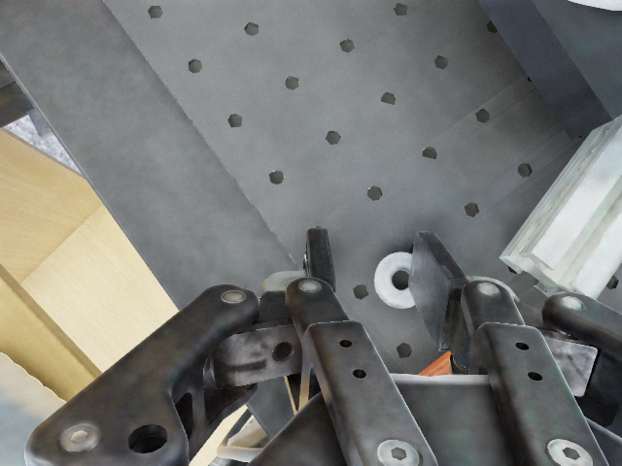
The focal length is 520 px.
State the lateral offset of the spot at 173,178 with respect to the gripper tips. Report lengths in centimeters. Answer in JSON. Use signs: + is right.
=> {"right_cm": -6.9}
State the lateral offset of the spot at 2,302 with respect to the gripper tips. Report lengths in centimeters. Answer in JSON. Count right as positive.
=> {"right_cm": -16.8}
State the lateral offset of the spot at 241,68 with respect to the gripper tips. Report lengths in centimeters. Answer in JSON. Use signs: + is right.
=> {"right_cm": -4.2}
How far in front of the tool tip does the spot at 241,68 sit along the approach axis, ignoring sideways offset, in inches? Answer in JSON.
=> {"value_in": 1.8}
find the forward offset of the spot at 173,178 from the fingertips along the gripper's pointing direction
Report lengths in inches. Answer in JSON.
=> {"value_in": 1.5}
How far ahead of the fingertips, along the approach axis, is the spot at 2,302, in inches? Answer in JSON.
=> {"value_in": 3.0}
